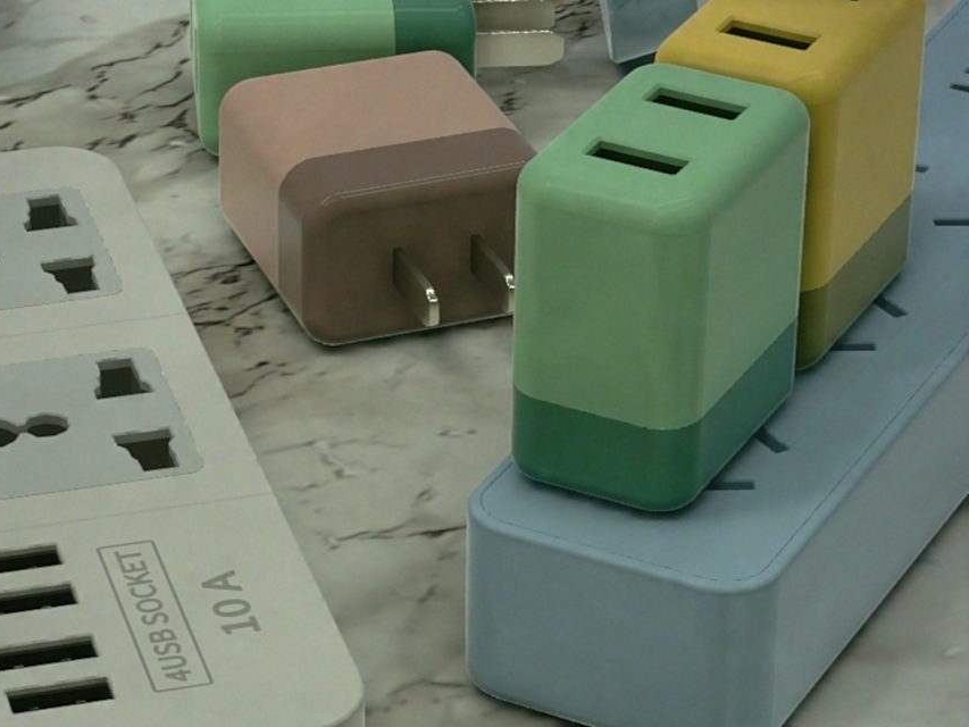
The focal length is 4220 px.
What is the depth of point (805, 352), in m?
0.58
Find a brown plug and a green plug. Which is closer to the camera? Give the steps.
Brown plug: at (366, 173), depth ≈ 64.0 cm
Green plug: at (670, 381), depth ≈ 54.0 cm
Depths: 54.0 < 64.0
Closer: green plug
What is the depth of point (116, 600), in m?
0.53
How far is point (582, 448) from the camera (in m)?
0.55
